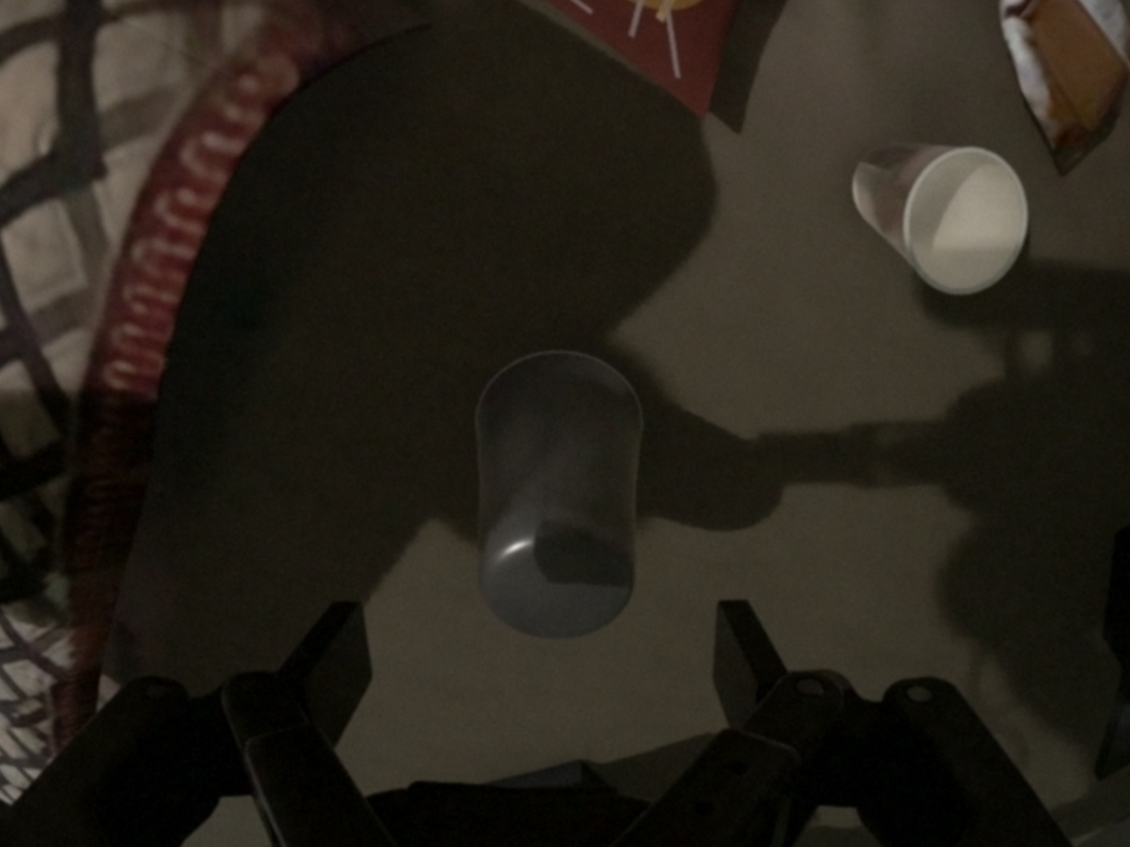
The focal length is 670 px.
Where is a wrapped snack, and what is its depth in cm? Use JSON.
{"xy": [1068, 12], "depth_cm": 17.0}
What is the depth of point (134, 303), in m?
0.12
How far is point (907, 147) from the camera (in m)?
0.21
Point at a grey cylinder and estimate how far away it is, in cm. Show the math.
Location: (546, 475)
Endpoints: (480, 495), (635, 495)
Apparent span = 635 - 480 = 155 px
True span ~ 5.6 cm
Depth = focal length * true span / apparent span = 670 * 5.6 / 155 = 24.2 cm
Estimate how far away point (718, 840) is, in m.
0.06
